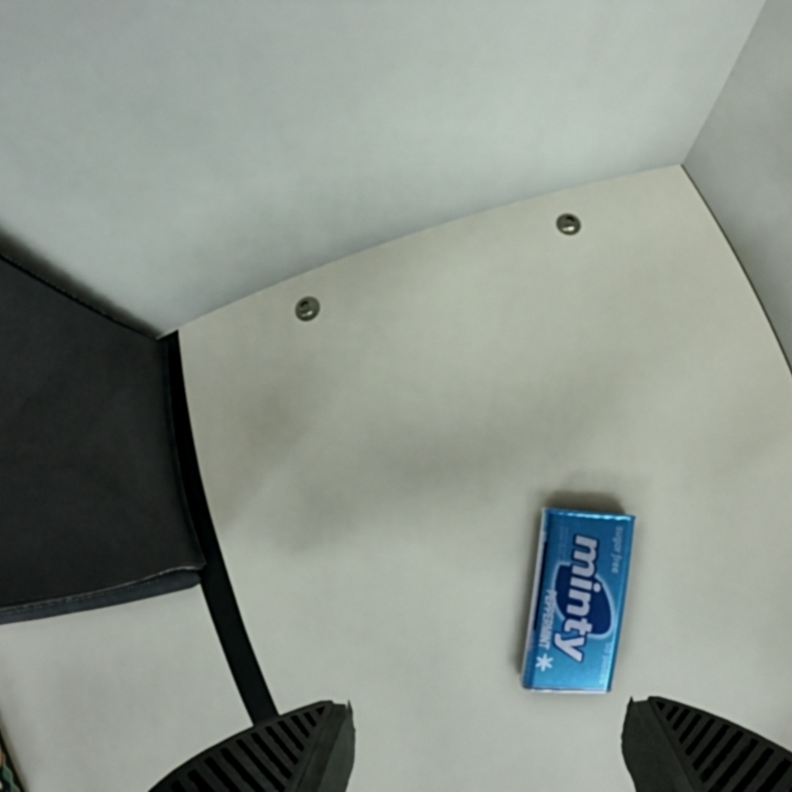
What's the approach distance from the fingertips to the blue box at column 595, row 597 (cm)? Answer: 6.9
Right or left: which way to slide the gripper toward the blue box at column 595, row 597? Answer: right
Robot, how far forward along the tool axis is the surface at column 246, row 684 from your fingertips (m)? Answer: 0.075
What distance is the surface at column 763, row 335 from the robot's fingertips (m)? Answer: 0.224
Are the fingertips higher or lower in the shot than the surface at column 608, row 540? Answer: lower
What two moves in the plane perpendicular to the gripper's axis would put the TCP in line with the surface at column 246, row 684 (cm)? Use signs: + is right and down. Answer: -11.3, 5.1
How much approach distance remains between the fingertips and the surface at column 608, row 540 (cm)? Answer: 7.6
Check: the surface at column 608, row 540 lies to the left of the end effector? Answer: no
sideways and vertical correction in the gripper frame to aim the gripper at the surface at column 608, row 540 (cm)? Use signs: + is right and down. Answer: 5.1, -3.0
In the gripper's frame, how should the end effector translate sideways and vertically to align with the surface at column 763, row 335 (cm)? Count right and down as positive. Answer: 15.0, -11.9
